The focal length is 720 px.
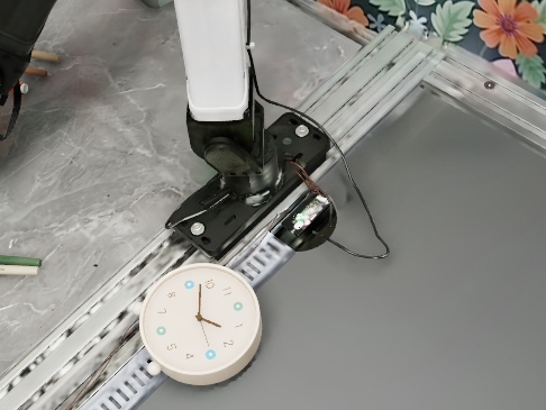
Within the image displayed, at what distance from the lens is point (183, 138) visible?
0.89m

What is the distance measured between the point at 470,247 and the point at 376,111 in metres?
0.21

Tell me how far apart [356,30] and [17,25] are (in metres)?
0.58

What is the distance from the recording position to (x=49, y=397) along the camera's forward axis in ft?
2.35

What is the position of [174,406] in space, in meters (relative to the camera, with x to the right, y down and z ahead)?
(-0.101, 0.206, 0.712)

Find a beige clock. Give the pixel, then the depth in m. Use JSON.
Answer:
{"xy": [210, 326], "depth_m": 0.711}

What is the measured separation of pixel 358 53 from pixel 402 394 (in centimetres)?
44.8

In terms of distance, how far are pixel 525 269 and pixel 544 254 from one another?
28mm

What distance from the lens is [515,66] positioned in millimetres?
897

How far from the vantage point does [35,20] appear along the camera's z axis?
0.58 meters

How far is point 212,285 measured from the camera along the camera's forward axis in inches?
28.94

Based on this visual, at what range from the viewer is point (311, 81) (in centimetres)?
93.0

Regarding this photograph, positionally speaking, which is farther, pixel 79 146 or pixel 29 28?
pixel 79 146

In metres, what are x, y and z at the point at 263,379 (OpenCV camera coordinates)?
(-0.010, 0.179, 0.724)

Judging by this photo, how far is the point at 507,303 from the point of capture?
29.76 inches

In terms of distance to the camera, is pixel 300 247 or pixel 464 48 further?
pixel 464 48

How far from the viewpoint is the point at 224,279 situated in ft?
2.42

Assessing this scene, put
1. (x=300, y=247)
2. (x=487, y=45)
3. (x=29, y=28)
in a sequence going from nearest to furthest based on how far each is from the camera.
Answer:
(x=29, y=28)
(x=300, y=247)
(x=487, y=45)
